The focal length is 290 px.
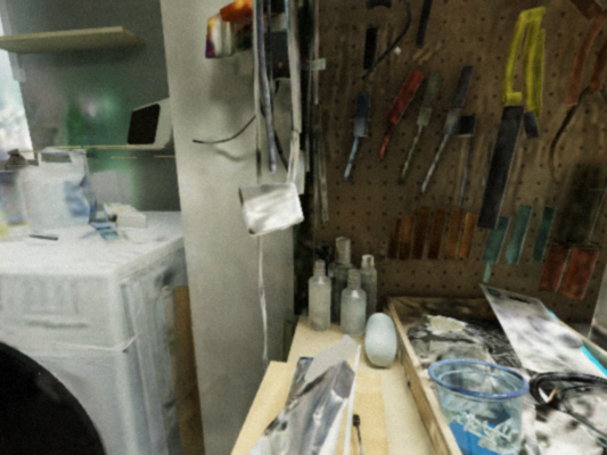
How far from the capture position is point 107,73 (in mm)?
1397

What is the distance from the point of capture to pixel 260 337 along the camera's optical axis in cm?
59.0

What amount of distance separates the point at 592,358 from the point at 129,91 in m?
1.798

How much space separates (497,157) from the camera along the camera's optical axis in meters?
0.414

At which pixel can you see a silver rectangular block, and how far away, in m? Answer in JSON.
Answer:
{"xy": [272, 200], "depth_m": 0.293}

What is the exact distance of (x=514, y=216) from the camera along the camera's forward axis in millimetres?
457

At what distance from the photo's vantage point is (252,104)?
49.0cm

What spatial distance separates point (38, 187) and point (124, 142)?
0.602 m

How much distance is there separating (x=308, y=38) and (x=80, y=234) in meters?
0.877

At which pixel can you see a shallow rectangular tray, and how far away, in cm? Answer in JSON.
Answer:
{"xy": [440, 441], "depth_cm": 25.1}

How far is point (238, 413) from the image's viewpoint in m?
0.639

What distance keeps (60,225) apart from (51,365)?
0.581 m

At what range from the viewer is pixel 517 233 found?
441mm

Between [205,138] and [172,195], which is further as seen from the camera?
[172,195]

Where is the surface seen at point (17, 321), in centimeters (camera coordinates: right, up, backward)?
(-58.2, -19.1, -58.7)

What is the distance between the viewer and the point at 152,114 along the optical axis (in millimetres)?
1321

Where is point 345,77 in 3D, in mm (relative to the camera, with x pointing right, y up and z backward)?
(64, 229, -440)

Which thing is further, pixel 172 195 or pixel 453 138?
pixel 172 195

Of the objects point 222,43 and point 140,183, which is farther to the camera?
point 140,183
